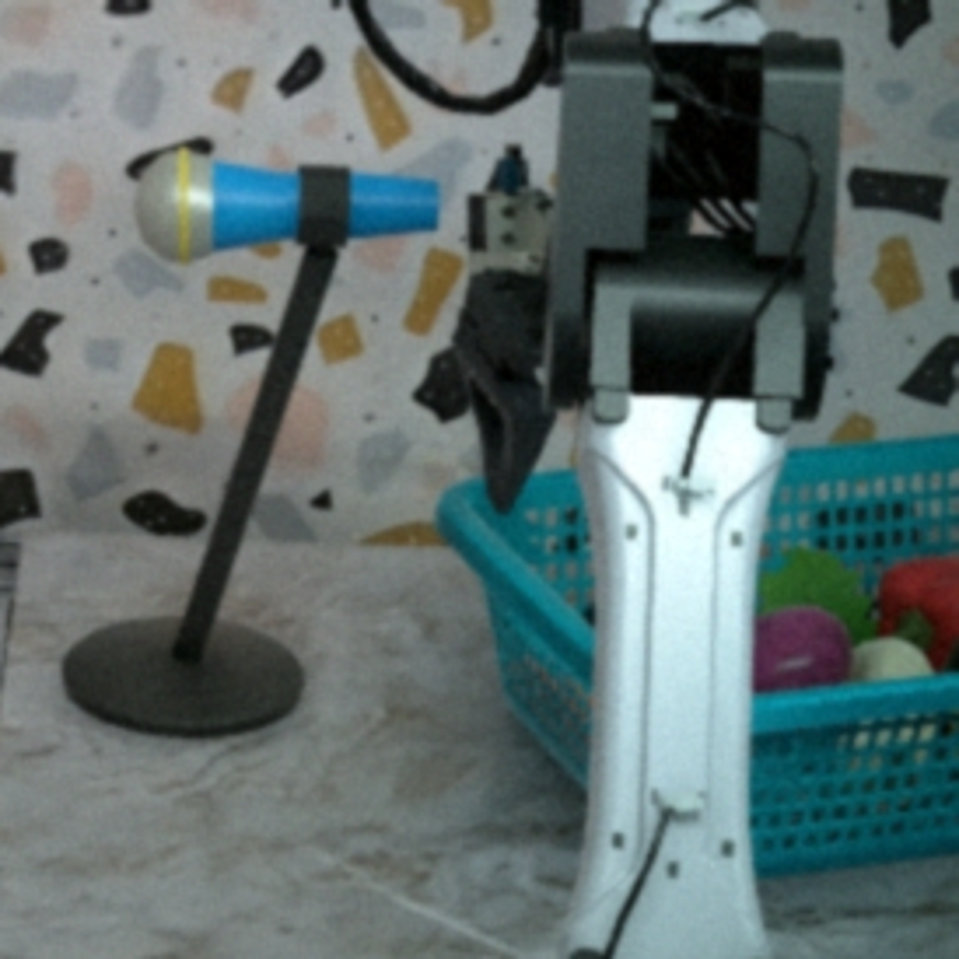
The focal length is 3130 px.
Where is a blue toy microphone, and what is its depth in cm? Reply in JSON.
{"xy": [201, 218], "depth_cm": 133.8}
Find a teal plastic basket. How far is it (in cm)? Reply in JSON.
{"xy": [915, 817], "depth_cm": 136.7}
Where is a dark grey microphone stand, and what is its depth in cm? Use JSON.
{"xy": [138, 659], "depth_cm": 152.4}
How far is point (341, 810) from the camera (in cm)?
142.0
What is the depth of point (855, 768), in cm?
139.4
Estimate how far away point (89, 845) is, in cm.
138.4
